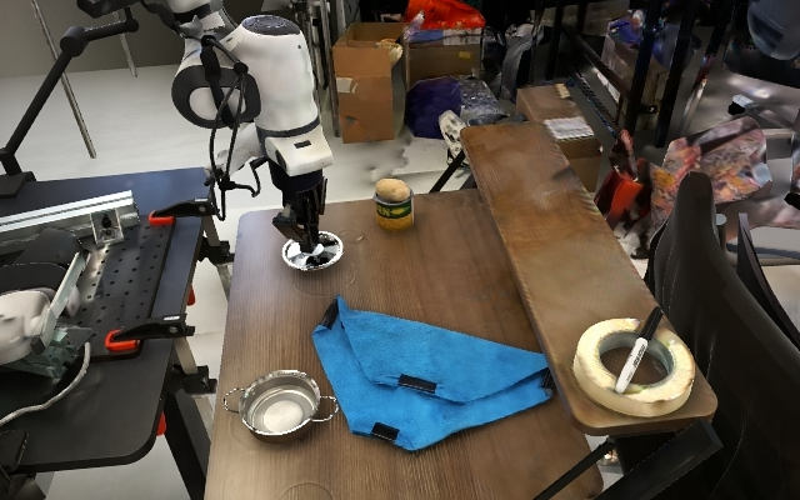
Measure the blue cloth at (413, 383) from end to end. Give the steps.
Actual size ≈ 27.0 cm
Edge pixels: (318, 356), (514, 413)
Size in the image = √((514 − 318)² + (413 − 356)²) = 204 px
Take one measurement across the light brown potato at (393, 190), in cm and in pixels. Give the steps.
Actual size ≈ 5.6 cm
Edge pixels: (376, 190), (409, 190)
Size in the image = 409 − 376 = 33 px
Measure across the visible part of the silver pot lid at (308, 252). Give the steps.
Actual size ≈ 9.7 cm
Edge pixels: (283, 260), (342, 243)
Size in the image = √((342 − 283)² + (260 − 243)²) = 61 px
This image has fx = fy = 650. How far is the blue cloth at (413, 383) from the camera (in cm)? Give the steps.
Distance from the camera = focal length × actual size / size in the image = 650 × 27.0 / 204 = 86.0 cm
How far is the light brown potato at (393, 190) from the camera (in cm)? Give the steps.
Distance from the camera = focal length × actual size / size in the image = 650 × 5.6 / 33 = 110.3 cm
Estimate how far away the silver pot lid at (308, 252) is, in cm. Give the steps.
Distance from the camera = focal length × actual size / size in the image = 650 × 9.7 / 61 = 103.4 cm
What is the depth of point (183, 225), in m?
1.034
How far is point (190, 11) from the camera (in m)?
0.870
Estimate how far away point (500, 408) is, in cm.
81.1
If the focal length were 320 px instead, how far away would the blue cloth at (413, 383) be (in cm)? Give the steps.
Distance from the camera = focal length × actual size / size in the image = 320 × 27.0 / 204 = 42.4 cm
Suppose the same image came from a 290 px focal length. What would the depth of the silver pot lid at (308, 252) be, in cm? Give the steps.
Distance from the camera = focal length × actual size / size in the image = 290 × 9.7 / 61 = 46.1 cm
